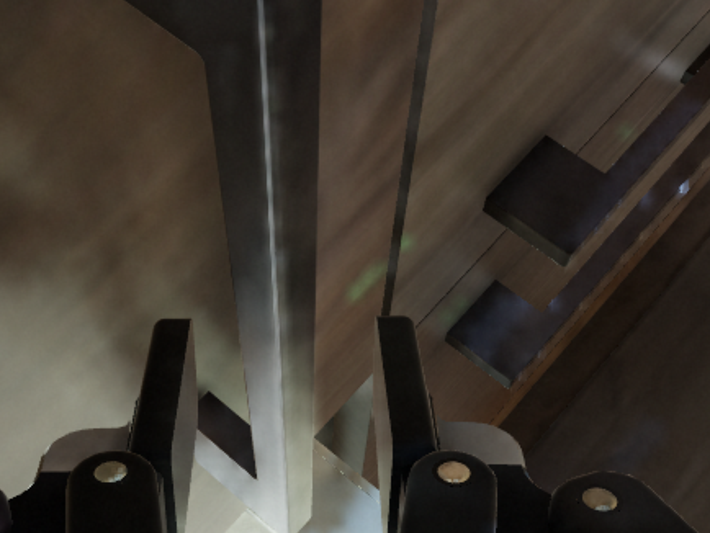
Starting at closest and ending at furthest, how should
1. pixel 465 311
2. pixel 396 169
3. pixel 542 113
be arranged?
pixel 396 169 < pixel 542 113 < pixel 465 311

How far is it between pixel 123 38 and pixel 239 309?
1.83 inches

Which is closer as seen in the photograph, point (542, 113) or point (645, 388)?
point (542, 113)

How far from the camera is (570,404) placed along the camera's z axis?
85.6 cm

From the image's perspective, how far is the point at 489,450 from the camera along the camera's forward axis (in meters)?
0.154

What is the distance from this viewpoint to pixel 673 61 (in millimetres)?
489

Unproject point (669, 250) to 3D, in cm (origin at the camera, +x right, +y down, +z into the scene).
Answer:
(27.2, -1.3, 94.9)

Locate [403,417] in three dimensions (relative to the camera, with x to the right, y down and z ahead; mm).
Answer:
(7, 22, 155)

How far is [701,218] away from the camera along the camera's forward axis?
967 mm

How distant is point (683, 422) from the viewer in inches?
33.61

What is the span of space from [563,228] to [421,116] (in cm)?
11.2

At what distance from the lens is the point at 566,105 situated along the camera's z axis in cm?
37.7

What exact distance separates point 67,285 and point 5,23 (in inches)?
2.29

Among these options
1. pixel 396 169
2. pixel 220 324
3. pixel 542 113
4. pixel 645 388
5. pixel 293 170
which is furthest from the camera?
pixel 645 388

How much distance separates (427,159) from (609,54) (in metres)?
0.124

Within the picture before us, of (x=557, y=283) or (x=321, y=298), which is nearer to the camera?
(x=321, y=298)

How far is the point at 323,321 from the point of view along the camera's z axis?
302 millimetres

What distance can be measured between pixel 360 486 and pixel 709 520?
0.509 metres

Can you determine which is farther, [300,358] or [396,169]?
[396,169]

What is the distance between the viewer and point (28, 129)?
14.2 centimetres

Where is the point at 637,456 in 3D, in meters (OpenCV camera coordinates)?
(0.217, 0.147, 0.837)

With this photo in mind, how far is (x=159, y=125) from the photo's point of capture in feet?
0.551

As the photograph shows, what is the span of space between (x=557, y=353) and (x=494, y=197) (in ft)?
1.733
